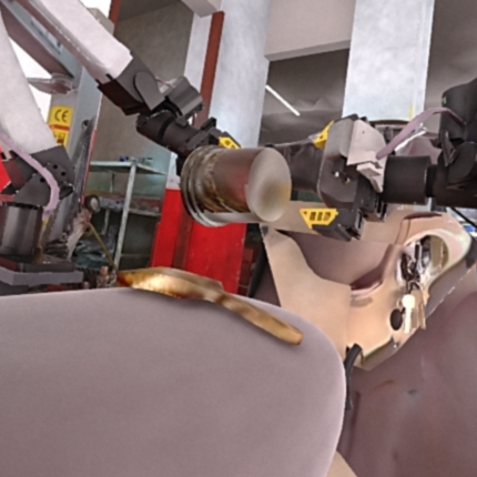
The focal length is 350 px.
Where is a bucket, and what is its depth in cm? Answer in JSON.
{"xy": [247, 191], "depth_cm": 43.6}
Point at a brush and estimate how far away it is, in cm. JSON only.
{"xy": [200, 285], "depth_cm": 28.7}
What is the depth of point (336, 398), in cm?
23.2
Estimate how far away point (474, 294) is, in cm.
55.9
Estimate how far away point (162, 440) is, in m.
0.127
